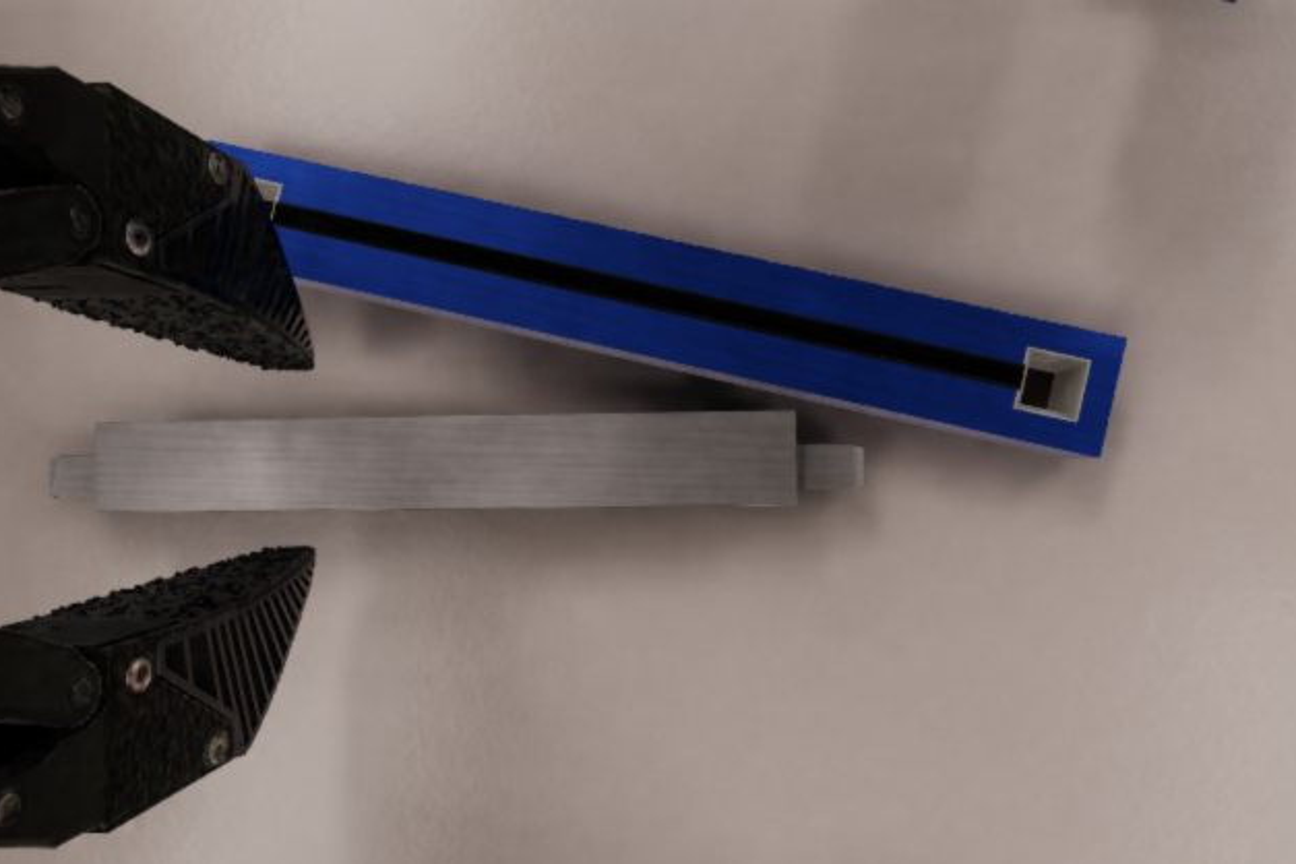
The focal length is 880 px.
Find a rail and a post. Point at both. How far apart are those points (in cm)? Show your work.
Rail: pixel (827, 354), depth ≈ 18.9 cm
Post: pixel (375, 459), depth ≈ 19.1 cm
Difference in the image plane ≈ 10.0 cm
Depth difference = 19.1 - 18.9 = 0.2 cm
Distance = √(difference in the image plane² + depth difference²) = √(10.0² + 0.2²) = 10.0 cm
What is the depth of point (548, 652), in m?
0.21
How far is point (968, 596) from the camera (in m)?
0.20
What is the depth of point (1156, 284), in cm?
20.1
